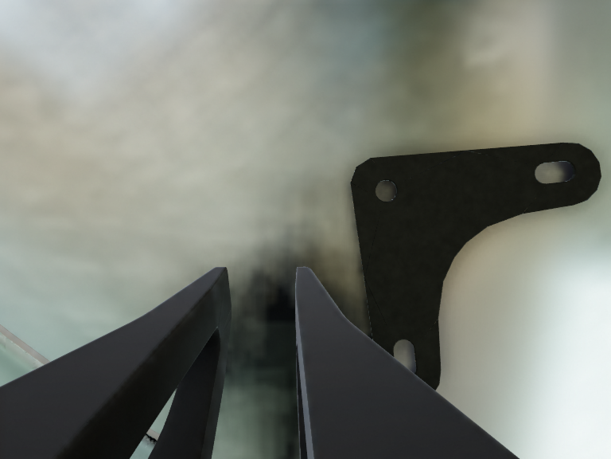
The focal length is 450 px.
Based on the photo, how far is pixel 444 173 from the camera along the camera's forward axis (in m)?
0.133

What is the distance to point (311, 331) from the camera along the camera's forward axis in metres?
0.064

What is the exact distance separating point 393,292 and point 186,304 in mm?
74

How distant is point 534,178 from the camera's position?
0.133 metres

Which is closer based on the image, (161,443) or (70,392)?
(70,392)

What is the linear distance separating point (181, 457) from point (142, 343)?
0.109 ft

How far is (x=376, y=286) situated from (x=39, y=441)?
0.341ft

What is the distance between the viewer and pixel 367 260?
13.4 centimetres

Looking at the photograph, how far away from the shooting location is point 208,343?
0.094m

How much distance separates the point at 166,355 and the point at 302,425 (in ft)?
0.114

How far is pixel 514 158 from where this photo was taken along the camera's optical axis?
5.25 inches

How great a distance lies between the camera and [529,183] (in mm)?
133

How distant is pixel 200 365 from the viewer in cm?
9.1

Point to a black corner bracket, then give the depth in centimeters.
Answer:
[400, 274], 13.3 centimeters

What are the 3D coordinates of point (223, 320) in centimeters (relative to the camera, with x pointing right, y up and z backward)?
(-1.8, -2.0, -9.9)

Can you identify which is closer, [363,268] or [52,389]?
[52,389]

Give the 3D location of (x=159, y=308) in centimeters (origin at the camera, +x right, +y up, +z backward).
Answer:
(-2.4, -1.3, -7.4)

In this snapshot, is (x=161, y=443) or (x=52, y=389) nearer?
(x=52, y=389)
